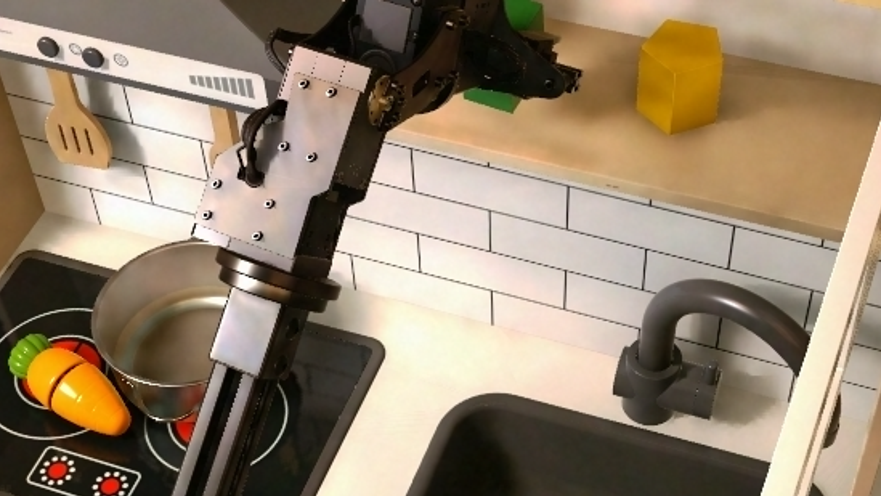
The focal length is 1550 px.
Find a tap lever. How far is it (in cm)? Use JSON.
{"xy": [714, 376], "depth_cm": 92.0}
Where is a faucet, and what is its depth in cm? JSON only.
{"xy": [700, 297], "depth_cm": 85.4}
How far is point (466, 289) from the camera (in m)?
1.002
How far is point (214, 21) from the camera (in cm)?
77.1
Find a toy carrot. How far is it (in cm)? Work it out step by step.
Pixel: (73, 400)
Opposite edges: (73, 422), (112, 384)
Size in the image = sqrt((112 - 73)^2 + (422 - 384)^2) = 54 px
True size ≈ 3.3 cm
Distance from the camera = focal length * true size / size in the image = 1550 * 3.3 / 54 = 94.7 cm
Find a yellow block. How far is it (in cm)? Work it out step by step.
Pixel: (666, 85)
Opposite edges: (672, 134), (685, 22)
Size in the image = sqrt((685 - 672)^2 + (134 - 22)^2) = 113 px
True size ≈ 5.4 cm
Distance from the camera = focal length * true size / size in the image = 1550 * 5.4 / 113 = 74.1 cm
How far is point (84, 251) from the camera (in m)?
1.082
